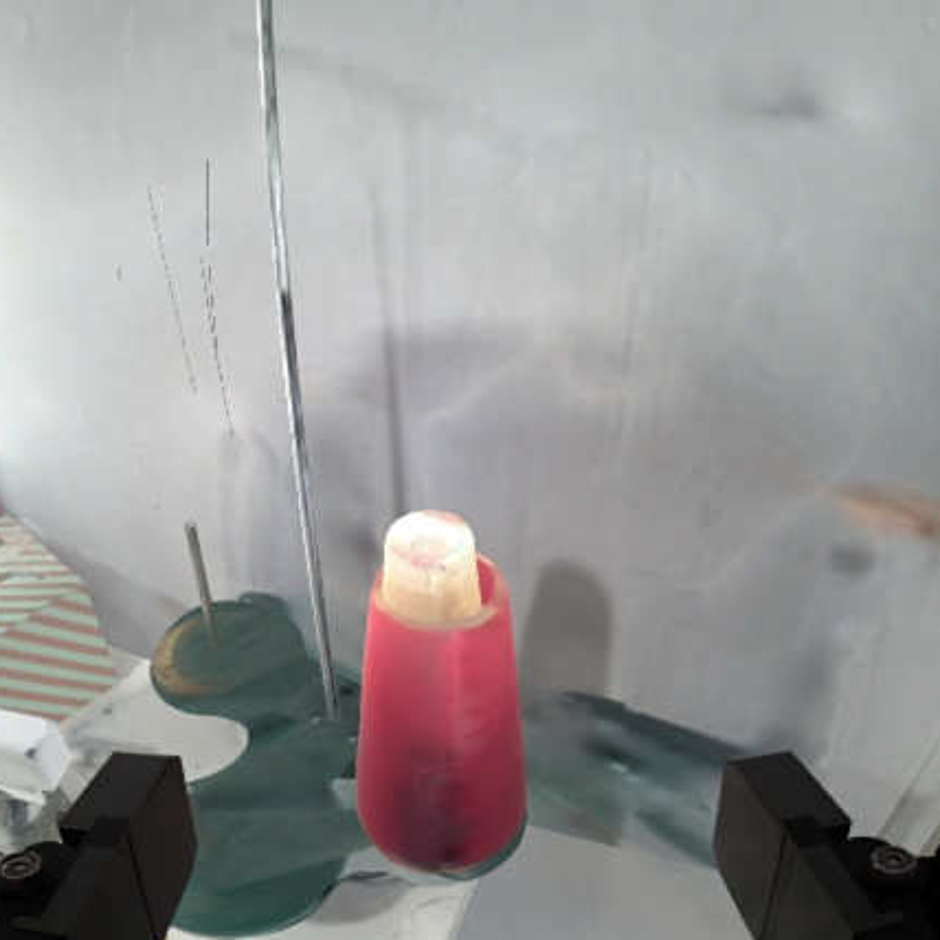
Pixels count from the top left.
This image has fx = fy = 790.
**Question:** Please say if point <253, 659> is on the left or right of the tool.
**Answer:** left

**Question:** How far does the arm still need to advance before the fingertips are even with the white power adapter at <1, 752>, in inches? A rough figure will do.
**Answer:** About 11 inches.

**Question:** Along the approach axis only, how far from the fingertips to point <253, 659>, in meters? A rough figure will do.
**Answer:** Approx. 0.34 meters.

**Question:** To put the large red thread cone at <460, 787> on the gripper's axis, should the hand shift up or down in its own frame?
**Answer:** It's down in the gripper's frame.

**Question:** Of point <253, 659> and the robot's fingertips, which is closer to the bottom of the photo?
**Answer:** The robot's fingertips are nearer the bottom of the photo than point <253, 659>.

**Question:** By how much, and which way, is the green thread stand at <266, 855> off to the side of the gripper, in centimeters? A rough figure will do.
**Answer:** From here, 8 centimeters left.

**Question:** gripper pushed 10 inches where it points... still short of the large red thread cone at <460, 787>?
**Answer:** no

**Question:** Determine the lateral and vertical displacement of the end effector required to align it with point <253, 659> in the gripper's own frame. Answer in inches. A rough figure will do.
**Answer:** Aligning the claw with point <253, 659> in the end effector's frame takes 4 inches left and 5 inches down.

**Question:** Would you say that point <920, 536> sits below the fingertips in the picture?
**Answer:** No.

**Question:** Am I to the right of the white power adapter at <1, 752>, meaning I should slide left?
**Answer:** yes

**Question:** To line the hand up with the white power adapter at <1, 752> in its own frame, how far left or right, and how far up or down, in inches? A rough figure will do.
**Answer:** It's 10 inches left and 7 inches down in the gripper's frame.

